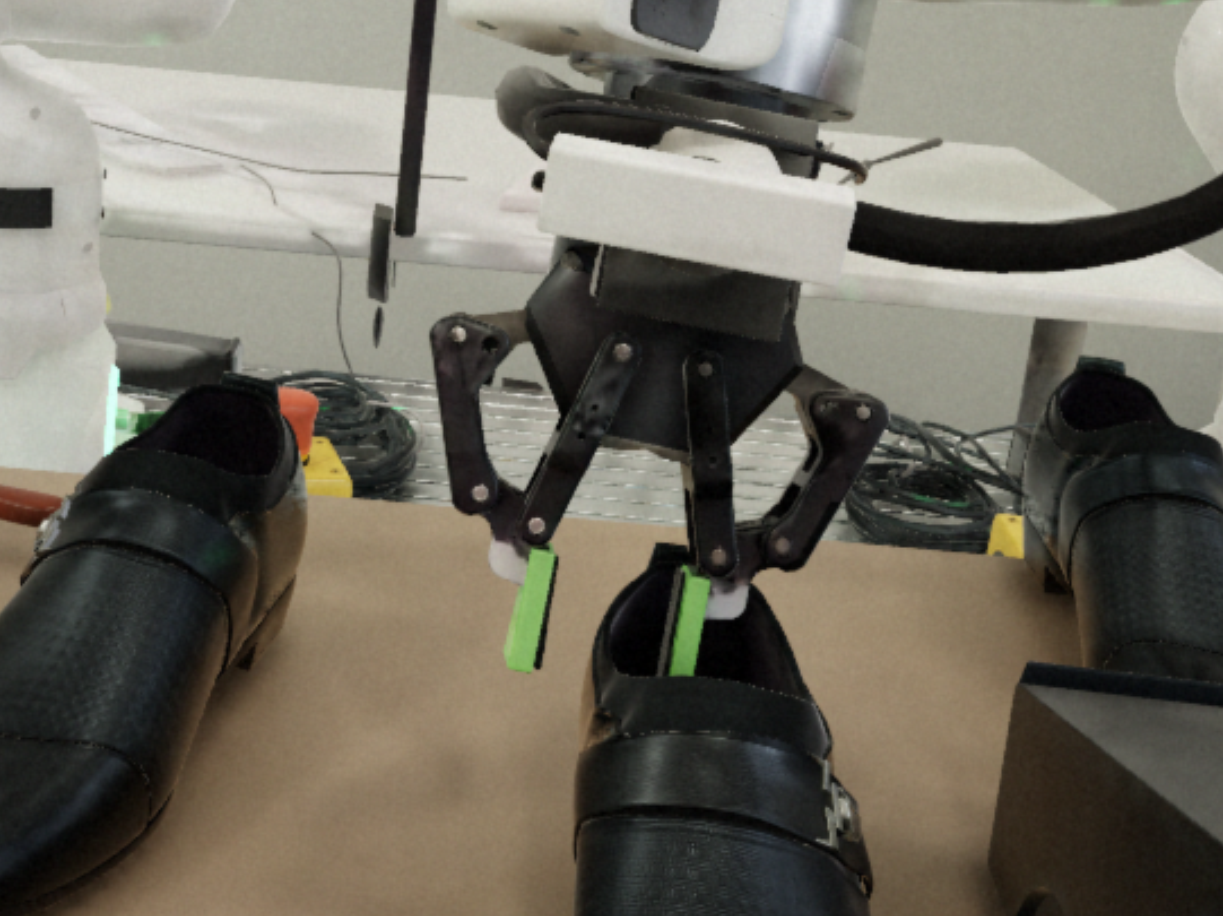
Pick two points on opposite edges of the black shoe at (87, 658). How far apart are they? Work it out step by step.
Actual size: about 7.7 cm
Edge pixels: (5, 606), (196, 726)
Size in pixels = sqrt((196 - 5)^2 + (726 - 606)^2) = 226 px
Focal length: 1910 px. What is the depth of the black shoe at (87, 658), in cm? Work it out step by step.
Depth = focal length * actual size / size in pixels = 1910 * 7.7 / 226 = 65.1 cm
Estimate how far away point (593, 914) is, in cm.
50.0
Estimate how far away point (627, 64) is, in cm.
54.6
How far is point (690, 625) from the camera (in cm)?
56.6
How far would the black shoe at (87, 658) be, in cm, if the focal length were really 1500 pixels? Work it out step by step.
Depth = focal length * actual size / size in pixels = 1500 * 7.7 / 226 = 51.1 cm
